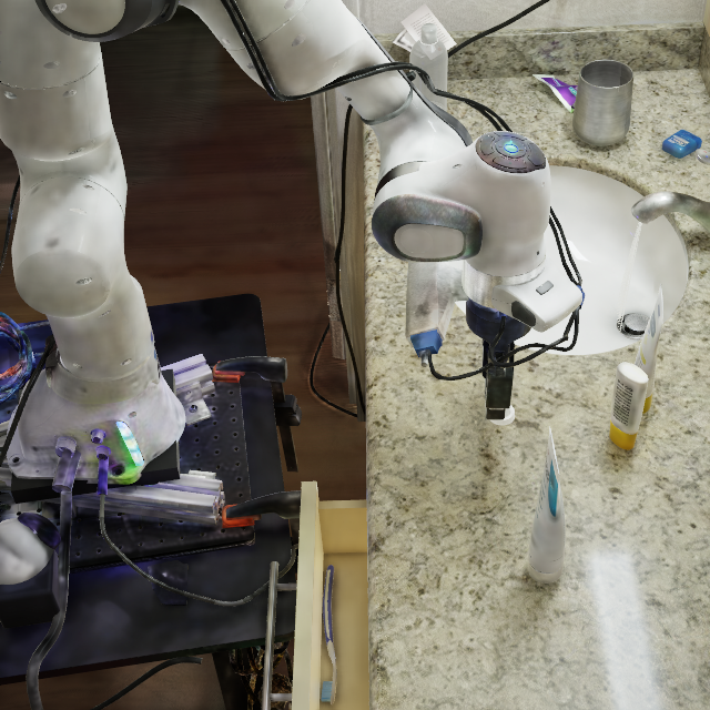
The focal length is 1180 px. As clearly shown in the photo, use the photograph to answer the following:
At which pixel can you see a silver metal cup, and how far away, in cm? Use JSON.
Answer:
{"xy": [590, 119], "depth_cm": 176.4}

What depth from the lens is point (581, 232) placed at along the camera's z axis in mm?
1841

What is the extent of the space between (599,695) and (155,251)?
2.10 m

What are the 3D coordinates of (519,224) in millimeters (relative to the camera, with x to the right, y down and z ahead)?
(162, -128, 1166)

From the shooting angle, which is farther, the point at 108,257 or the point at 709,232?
the point at 709,232

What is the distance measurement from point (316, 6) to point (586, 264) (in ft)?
2.94

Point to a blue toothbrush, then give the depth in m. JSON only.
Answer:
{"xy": [327, 693], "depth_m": 1.338}

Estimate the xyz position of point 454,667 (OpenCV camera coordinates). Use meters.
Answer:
(0.100, 0.314, 1.189)

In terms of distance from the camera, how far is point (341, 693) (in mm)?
1349

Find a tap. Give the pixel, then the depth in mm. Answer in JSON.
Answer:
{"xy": [647, 211], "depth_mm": 1585}

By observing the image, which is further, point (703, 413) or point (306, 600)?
point (703, 413)

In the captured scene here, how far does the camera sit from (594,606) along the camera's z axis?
1231 mm

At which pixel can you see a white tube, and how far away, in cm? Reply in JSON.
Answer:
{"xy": [629, 387], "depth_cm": 130.7}

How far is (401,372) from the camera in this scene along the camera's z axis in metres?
1.49

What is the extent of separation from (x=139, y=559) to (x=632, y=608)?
587 mm

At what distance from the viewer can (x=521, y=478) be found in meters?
1.36

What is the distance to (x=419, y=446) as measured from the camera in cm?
139.8

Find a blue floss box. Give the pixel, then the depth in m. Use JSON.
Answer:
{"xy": [680, 150], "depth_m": 1.763}

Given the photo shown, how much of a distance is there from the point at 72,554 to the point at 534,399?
592mm

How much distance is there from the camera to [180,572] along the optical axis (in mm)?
1424

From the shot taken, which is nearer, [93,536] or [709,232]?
[93,536]

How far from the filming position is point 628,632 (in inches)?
47.52
